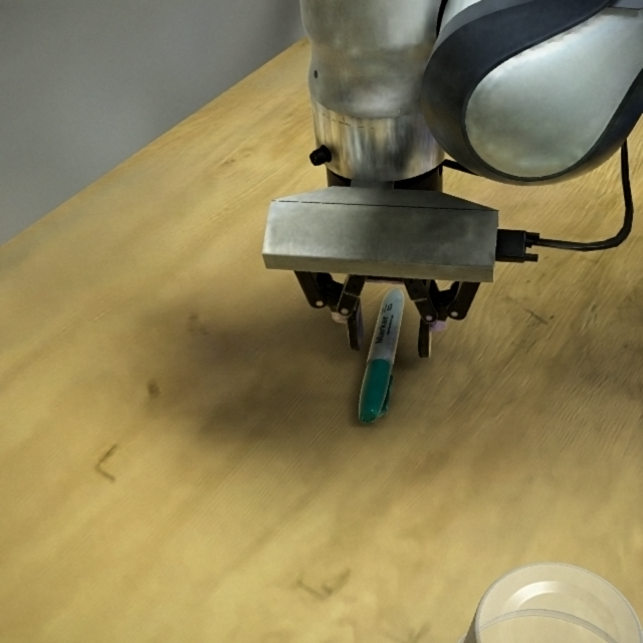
* **distance camera to the point at <398, 376>:** 30.0 inches.
* **depth reading for the point at <615, 558>:** 25.0 inches.
* **the point at <585, 204> distance from viewpoint:** 35.6 inches.
* **the point at <234, 626> depth value:** 24.2 inches.
